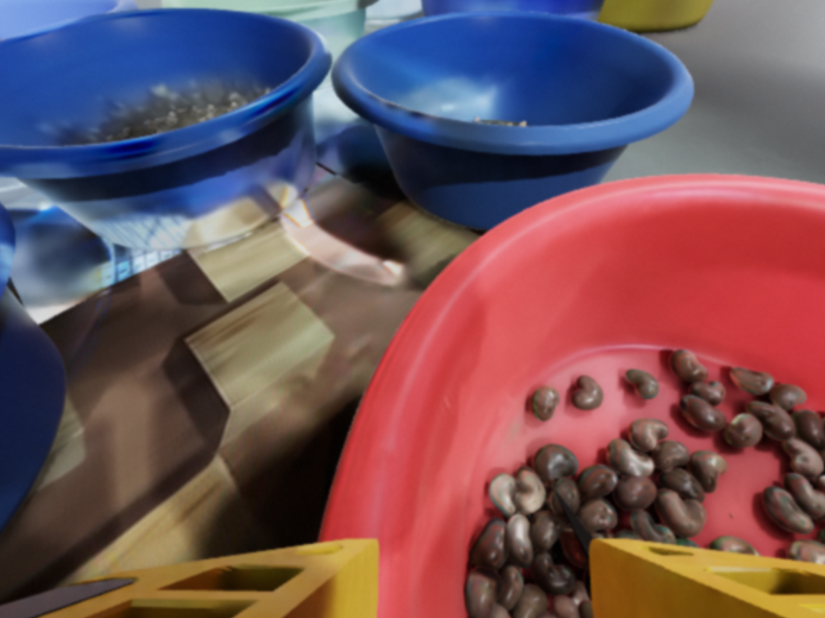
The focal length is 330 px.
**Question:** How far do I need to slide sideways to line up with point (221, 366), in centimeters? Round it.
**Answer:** left: 22 centimeters

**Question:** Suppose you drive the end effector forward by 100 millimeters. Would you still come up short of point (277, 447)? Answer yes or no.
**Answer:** yes

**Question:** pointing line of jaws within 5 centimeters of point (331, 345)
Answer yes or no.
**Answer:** no

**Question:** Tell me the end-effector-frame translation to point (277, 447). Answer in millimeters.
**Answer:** left: 144 millimeters, then down: 55 millimeters, then forward: 228 millimeters

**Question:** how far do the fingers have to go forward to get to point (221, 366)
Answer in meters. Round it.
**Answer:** 0.27 meters

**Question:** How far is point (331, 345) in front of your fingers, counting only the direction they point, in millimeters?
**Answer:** 280 millimeters

